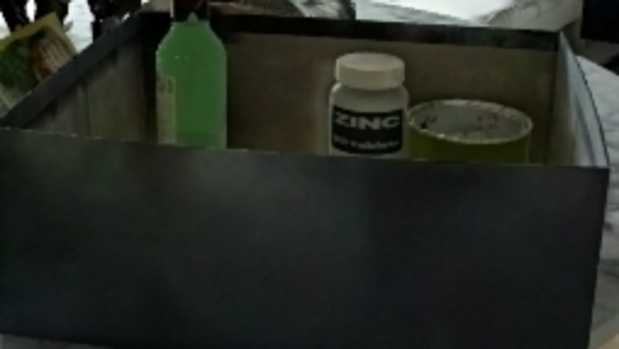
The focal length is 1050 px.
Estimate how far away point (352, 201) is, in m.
0.497
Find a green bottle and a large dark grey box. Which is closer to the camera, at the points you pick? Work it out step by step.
Green bottle: at (198, 76), depth ≈ 71.4 cm
Large dark grey box: at (493, 257), depth ≈ 49.4 cm
Comparison: 49.4 < 71.4
Answer: large dark grey box
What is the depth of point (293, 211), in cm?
50.3
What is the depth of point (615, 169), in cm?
79.0
